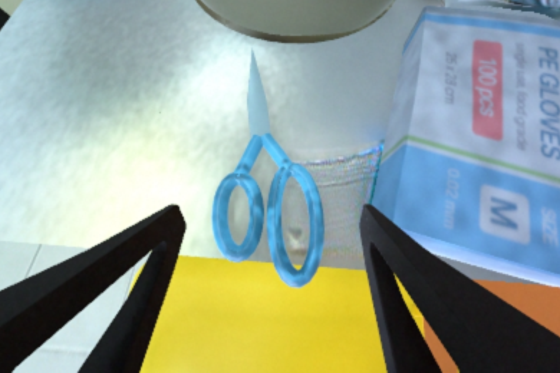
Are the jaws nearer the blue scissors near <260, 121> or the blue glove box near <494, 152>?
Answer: The blue scissors.
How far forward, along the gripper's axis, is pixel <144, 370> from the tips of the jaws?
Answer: ~0.012 m.
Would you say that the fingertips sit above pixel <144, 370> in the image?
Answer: Yes.
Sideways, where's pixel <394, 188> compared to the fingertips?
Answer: 0.060 m to the right.
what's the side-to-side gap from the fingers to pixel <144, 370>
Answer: 0.170 m to the left.
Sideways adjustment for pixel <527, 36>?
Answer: 0.161 m to the right.
